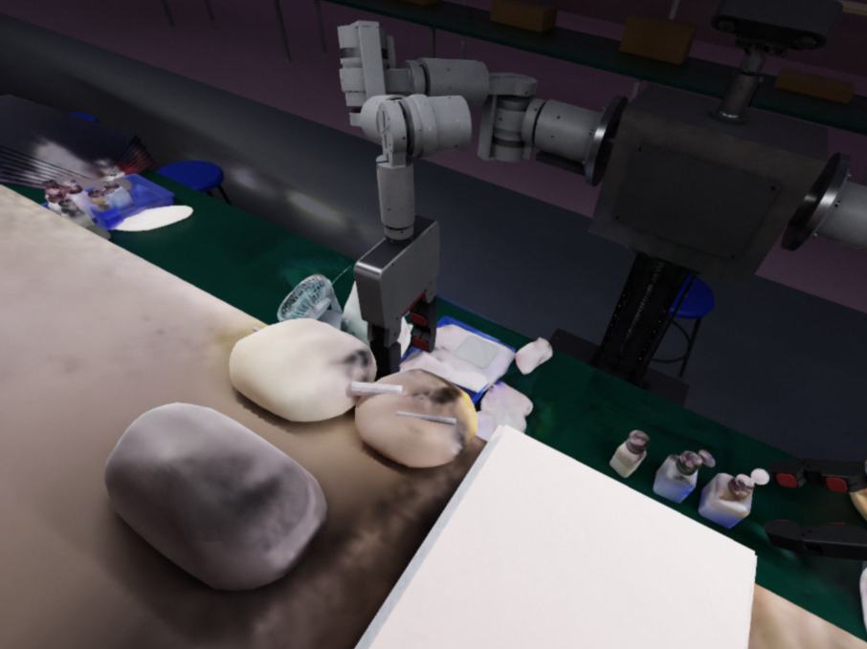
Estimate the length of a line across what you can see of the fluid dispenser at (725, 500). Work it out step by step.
Actual size ≈ 9.7 cm
Edge pixels: (703, 489), (749, 512)
Size in pixels = √((749 - 703)² + (512 - 489)²) = 51 px
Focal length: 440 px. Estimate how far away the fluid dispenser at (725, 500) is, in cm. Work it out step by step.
Depth = focal length · actual size / size in pixels = 440 · 9.7 / 51 = 83.7 cm
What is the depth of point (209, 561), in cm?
27.8
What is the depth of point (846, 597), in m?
0.782
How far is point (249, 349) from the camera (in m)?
0.392
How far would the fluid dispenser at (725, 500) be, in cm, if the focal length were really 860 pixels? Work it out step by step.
Depth = focal length · actual size / size in pixels = 860 · 9.7 / 51 = 163.6 cm
